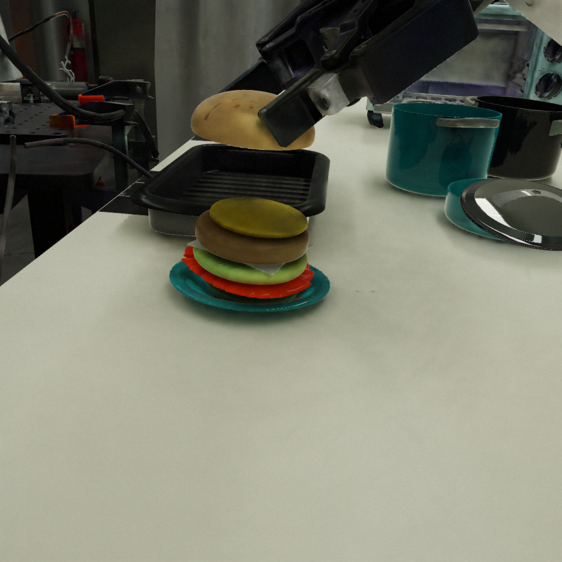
Between the teal pot located at (424, 165) and the black pot lid located at (535, 220), the one that comes first in depth is the black pot lid.
The photo places the yellow cheese slice located at (263, 215) at a depth of 32 centimeters.
The range from the camera to point (108, 489) is 20 centimeters.
The distance of the black pot lid located at (535, 220) from the teal pot located at (424, 165) is about 16 centimeters.
A string stretched from point (123, 131) to the yellow cheese slice located at (263, 215) would measure 36 centimeters.
